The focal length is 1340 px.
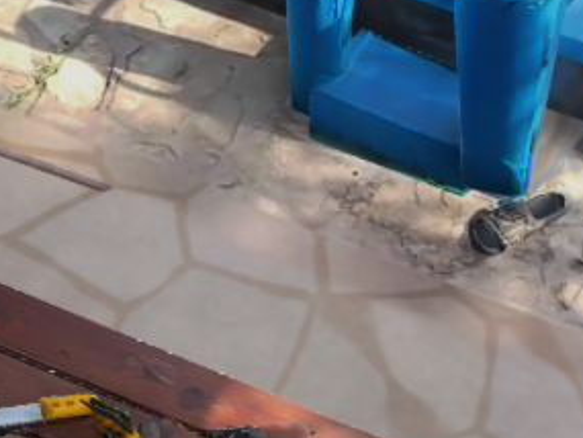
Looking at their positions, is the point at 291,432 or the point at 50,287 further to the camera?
the point at 50,287

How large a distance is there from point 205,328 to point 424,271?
21.29 inches

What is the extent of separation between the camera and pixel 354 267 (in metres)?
3.19

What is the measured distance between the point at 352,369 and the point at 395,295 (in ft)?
0.77

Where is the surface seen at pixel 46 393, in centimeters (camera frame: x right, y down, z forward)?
(-36.2, 25.9, 201.8)

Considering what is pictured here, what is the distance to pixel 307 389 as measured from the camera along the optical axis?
2957 millimetres

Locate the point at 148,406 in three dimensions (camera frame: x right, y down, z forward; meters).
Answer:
(-0.211, 0.278, 2.007)

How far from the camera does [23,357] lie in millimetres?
2066

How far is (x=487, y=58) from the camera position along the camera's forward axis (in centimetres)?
294.3

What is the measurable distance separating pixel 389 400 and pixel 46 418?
1153mm

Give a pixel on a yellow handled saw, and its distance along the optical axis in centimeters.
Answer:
[64,408], 196.7 centimeters

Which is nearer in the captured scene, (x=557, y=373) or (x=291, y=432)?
(x=291, y=432)

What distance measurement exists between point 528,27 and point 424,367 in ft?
2.59

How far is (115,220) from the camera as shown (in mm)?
3259

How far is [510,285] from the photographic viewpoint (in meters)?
3.16

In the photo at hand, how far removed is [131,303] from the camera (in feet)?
10.14

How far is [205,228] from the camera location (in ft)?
10.66
